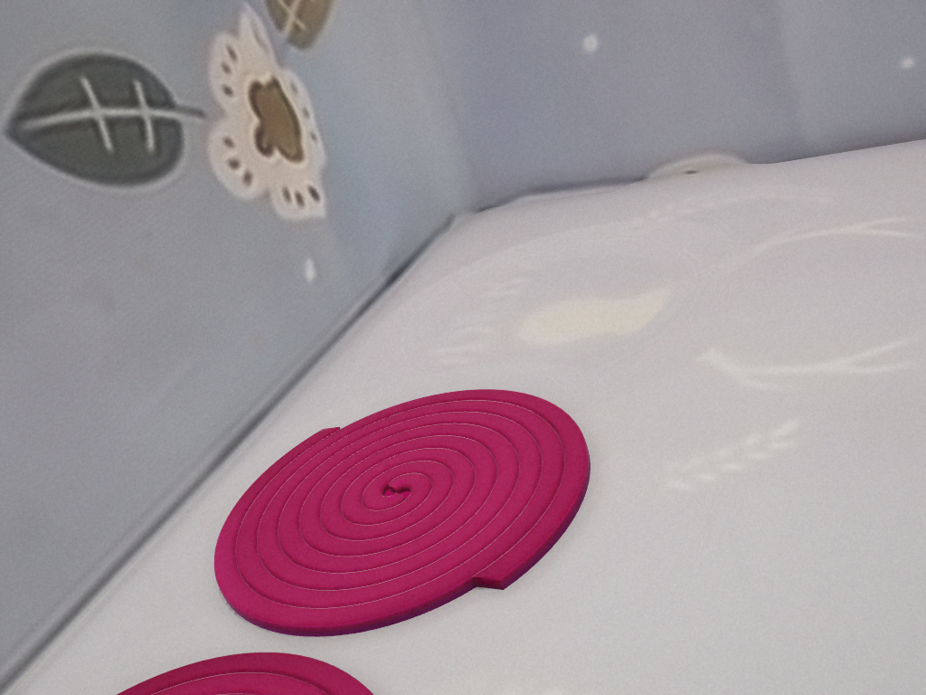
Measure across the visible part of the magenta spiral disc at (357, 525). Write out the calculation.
Actual size ≈ 12.4 cm
Edge pixels: (214, 571), (589, 453)
Apparent size = √((589 − 214)² + (571 − 453)²) = 393 px
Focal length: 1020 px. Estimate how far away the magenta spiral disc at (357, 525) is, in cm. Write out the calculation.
Distance = focal length × actual size ÷ apparent size = 1020 × 12.4 ÷ 393 = 32.2 cm
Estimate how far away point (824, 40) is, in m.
0.465
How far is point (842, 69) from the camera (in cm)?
46.7
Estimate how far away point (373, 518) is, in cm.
32.1
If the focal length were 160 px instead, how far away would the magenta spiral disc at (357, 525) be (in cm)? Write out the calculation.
Distance = focal length × actual size ÷ apparent size = 160 × 12.4 ÷ 393 = 5.0 cm
